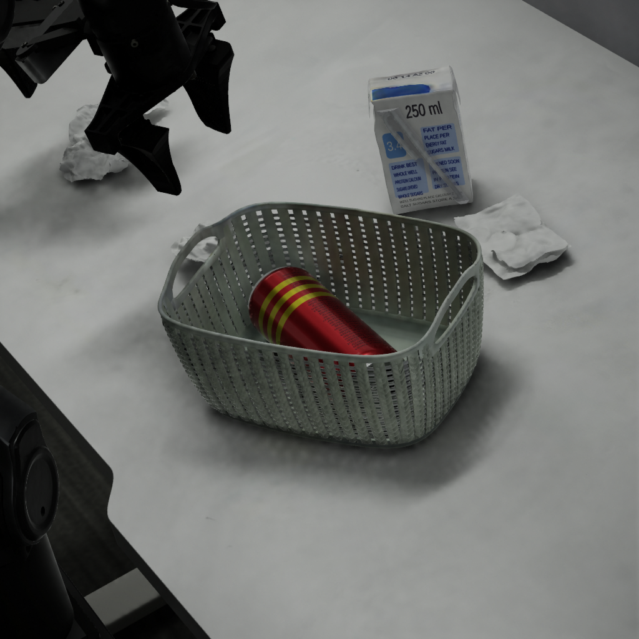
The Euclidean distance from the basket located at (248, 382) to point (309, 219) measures 15 cm.
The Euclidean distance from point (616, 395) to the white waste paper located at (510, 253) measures 18 cm.
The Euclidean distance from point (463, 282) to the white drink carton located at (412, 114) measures 23 cm.
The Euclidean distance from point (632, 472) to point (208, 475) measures 29 cm.
